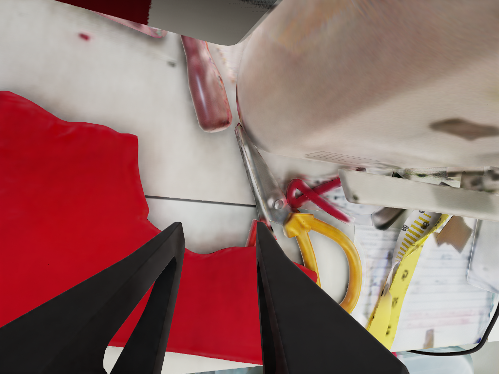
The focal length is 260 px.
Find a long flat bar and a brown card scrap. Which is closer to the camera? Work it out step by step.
Long flat bar: at (376, 189), depth ≈ 12.3 cm
Brown card scrap: at (451, 230), depth ≈ 24.8 cm
Comparison: 12.3 < 24.8
Answer: long flat bar
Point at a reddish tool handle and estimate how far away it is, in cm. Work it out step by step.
Location: (208, 76)
Edge pixels: (188, 86), (221, 77)
Size in pixels = √((221 − 188)² + (86 − 77)²) = 34 px
True size ≈ 2.1 cm
Distance from the camera = focal length × true size ÷ size in pixels = 260 × 2.1 ÷ 34 = 16.1 cm
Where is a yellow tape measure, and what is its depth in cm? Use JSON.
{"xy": [414, 237], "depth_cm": 21.1}
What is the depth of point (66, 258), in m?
0.141
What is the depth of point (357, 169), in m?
0.211
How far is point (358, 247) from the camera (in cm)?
21.8
